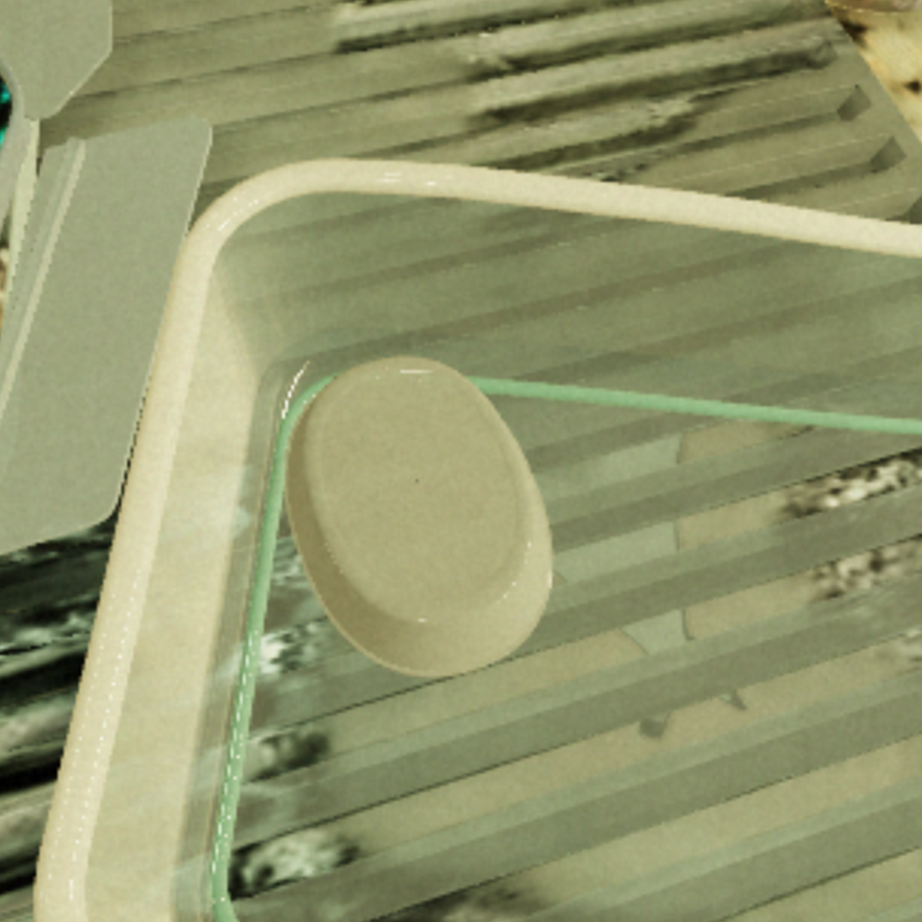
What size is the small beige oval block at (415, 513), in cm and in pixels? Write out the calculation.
True size ≈ 6.7 cm
Edges: (366, 364), (468, 672)
Apparent size = √((468 - 366)² + (672 - 364)²) = 324 px
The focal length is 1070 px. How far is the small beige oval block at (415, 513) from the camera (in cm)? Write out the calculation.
Distance from the camera = focal length × true size / apparent size = 1070 × 6.7 / 324 = 22.1 cm
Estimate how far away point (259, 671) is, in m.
0.212
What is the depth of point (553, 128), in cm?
28.4
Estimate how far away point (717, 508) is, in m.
0.235
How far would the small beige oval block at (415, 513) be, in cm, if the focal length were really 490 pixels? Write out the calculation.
Distance from the camera = focal length × true size / apparent size = 490 × 6.7 / 324 = 10.1 cm
